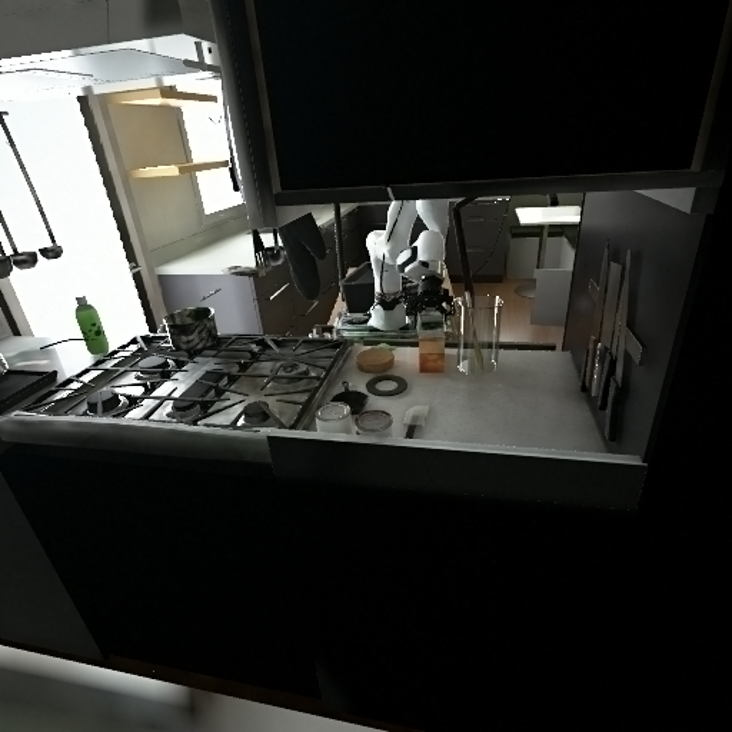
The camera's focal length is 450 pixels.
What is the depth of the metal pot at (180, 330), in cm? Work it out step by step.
Actual size: about 14.9 cm
Edge pixels: (167, 333), (215, 324)
Apparent size = sqrt((215 - 167)^2 + (333 - 324)^2) = 49 px
Distance = focal length * actual size / apparent size = 450 * 14.9 / 49 = 136.8 cm
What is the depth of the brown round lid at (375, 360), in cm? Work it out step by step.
Actual size: about 11.1 cm
Edge pixels: (356, 360), (394, 360)
Apparent size = 394 - 356 = 38 px
Distance = focal length * actual size / apparent size = 450 * 11.1 / 38 = 131.4 cm
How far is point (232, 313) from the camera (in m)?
2.723
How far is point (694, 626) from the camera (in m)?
0.926
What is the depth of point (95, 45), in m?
0.640
